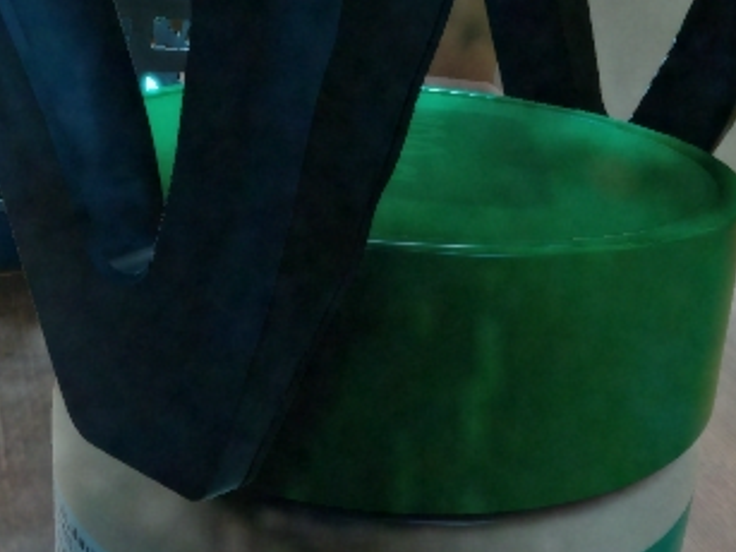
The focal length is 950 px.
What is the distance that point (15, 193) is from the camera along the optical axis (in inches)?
2.59

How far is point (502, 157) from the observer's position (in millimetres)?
92

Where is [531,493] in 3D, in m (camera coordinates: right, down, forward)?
(0.012, 0.016, 0.072)

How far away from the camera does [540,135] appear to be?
103 millimetres

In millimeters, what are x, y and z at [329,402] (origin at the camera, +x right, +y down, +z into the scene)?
(-3, 9, 68)

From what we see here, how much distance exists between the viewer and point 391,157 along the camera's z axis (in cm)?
5.3

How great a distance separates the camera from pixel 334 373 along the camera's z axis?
67 mm

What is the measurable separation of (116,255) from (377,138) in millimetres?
21

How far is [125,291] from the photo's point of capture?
0.061 m

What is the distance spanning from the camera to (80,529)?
0.282 ft

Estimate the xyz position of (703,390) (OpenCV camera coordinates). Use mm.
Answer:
(28, 9, 82)

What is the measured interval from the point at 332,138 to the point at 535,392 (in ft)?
0.098

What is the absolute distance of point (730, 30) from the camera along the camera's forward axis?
101 mm

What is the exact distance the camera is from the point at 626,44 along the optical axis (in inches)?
26.98

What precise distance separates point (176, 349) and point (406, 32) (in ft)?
0.082
